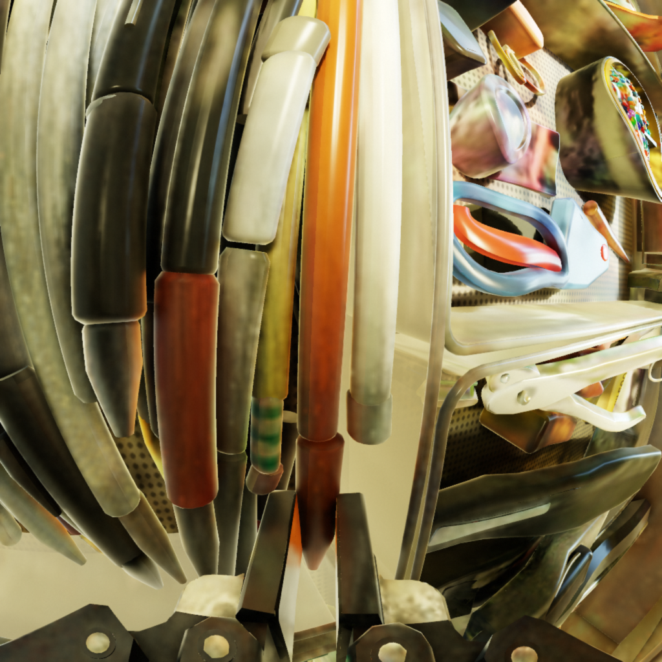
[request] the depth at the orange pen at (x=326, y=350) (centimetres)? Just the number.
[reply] 6.1
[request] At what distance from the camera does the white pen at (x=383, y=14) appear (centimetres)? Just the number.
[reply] 4.5
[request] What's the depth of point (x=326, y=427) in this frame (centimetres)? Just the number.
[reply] 6.7
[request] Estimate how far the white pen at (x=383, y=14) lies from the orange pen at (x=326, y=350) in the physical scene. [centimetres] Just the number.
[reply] 6.7
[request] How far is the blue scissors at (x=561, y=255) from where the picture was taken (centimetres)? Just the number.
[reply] 9.5
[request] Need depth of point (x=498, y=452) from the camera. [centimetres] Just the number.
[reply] 14.5
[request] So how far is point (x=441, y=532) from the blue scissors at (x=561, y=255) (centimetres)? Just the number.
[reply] 10.2
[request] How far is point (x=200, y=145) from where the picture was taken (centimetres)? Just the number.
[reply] 4.2
